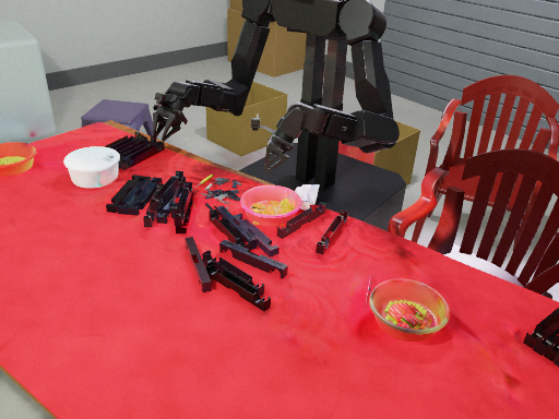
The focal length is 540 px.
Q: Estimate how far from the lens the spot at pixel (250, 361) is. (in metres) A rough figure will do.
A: 1.1
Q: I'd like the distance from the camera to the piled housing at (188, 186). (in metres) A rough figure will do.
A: 1.6
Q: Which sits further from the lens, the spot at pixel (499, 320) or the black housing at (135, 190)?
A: black housing at (135, 190)
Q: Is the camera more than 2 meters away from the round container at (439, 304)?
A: no
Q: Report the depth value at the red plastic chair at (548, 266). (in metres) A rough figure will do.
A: 1.5
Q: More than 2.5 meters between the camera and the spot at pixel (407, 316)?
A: no
